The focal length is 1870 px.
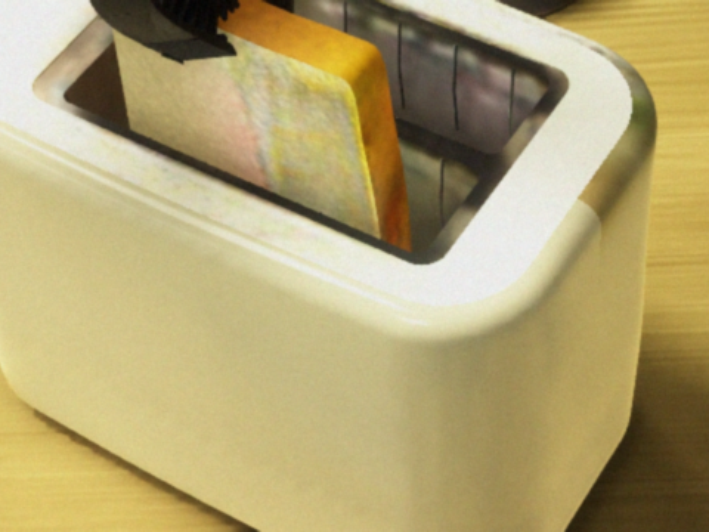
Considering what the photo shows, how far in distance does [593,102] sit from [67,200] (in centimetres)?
16.1

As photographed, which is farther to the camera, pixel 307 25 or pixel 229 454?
pixel 229 454

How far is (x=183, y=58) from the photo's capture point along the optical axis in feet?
1.756

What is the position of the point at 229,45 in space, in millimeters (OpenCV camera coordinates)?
(-35, -61, 519)

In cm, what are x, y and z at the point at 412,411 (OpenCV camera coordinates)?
(1.7, 4.2, 54.3)

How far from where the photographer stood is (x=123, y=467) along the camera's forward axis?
68.5 centimetres

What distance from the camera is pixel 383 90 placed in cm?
51.5

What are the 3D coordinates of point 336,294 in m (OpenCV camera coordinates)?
(-0.005, 0.008, 0.523)

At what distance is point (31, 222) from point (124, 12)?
102mm

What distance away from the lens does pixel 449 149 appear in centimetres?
55.4

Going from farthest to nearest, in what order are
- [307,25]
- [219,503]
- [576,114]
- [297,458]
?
[219,503]
[297,458]
[576,114]
[307,25]

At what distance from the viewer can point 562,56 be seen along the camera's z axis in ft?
1.883

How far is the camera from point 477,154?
552 mm

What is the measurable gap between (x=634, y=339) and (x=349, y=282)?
14.1 cm

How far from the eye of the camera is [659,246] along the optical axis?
0.737 meters

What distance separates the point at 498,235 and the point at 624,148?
0.164 ft

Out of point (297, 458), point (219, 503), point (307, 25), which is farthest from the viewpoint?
point (219, 503)

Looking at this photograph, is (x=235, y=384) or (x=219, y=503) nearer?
(x=235, y=384)

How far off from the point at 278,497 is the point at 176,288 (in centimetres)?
9.8

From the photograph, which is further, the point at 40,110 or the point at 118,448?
the point at 118,448

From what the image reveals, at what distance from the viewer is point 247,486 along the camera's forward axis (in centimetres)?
63.2

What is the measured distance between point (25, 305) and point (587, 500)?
0.209 metres

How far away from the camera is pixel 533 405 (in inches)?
21.88
